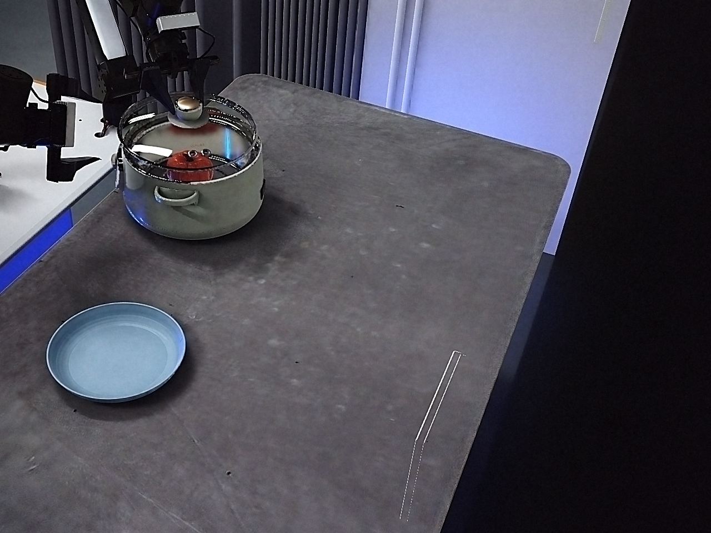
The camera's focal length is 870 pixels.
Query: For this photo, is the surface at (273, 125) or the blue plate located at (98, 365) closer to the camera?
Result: the blue plate located at (98, 365)
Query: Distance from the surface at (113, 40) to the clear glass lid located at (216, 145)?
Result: roughly 0.41 m
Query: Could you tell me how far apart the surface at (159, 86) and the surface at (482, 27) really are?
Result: roughly 1.27 m
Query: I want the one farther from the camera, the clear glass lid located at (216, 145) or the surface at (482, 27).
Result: the surface at (482, 27)
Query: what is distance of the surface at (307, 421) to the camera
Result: roughly 1.23 m
